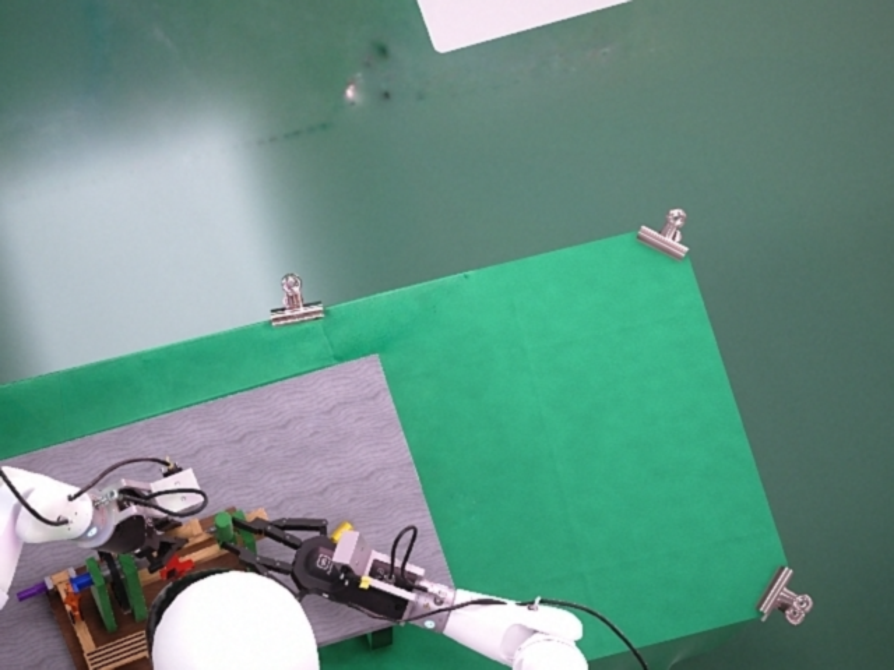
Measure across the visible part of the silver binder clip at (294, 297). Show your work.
True size ≈ 7.0 cm
Edge pixels: (290, 273), (298, 321)
Size in the image = √((298 - 290)² + (321 - 273)²) = 49 px
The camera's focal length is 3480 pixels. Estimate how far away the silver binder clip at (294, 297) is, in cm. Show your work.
Depth = focal length · true size / size in the image = 3480 · 7.0 / 49 = 497.1 cm
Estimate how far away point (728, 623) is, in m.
4.767
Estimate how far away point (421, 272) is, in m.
5.692
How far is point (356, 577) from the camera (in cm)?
438.4
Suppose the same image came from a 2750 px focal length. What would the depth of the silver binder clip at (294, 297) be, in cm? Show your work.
Depth = focal length · true size / size in the image = 2750 · 7.0 / 49 = 392.9 cm
